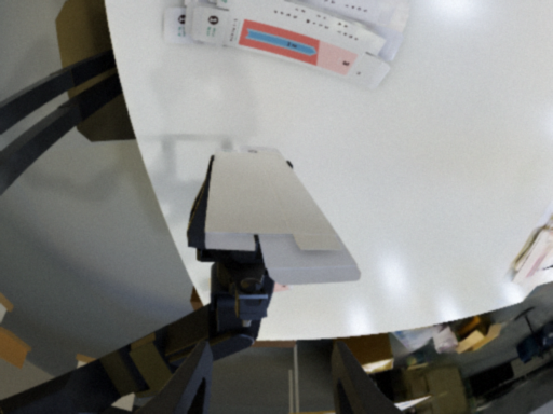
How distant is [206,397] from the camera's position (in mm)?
89

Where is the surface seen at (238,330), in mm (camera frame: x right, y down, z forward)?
(-51, 163, 338)

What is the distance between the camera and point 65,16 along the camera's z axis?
62.5 cm

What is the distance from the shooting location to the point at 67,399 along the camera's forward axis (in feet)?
0.847

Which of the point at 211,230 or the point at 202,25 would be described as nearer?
the point at 211,230

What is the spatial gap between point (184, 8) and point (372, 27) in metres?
0.219

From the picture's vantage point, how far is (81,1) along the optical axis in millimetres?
604

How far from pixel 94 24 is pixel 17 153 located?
636mm

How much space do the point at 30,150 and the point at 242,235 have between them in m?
0.557

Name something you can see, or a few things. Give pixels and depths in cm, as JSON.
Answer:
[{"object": "white cardboard packaging", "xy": [173, 33], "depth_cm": 27.6}]

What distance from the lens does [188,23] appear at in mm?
260

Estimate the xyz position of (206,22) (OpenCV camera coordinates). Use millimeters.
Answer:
(-79, -209, 257)

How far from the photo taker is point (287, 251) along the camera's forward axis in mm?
138

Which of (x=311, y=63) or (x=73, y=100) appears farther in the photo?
(x=73, y=100)

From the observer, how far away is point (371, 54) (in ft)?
0.930

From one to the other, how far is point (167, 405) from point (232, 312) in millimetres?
268

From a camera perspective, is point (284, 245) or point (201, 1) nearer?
point (284, 245)

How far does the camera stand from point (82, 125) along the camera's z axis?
92.1 cm
